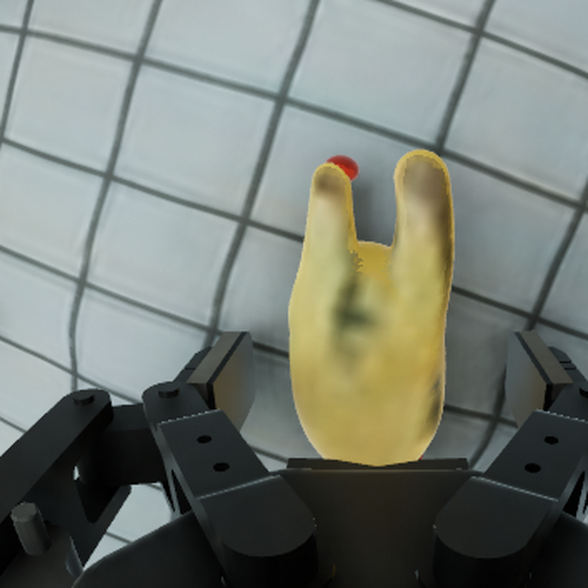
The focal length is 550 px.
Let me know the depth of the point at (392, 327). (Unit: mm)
Maybe 126 millimeters.
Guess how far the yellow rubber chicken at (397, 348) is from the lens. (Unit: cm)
Estimated at 12.6 centimeters.
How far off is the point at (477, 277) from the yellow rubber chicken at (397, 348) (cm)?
roughly 4.8 centimeters
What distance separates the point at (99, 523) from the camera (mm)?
It's roughly 103 millimeters from the lens.
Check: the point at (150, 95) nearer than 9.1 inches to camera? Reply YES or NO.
YES
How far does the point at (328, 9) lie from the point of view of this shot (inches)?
Roughly 5.5 inches.
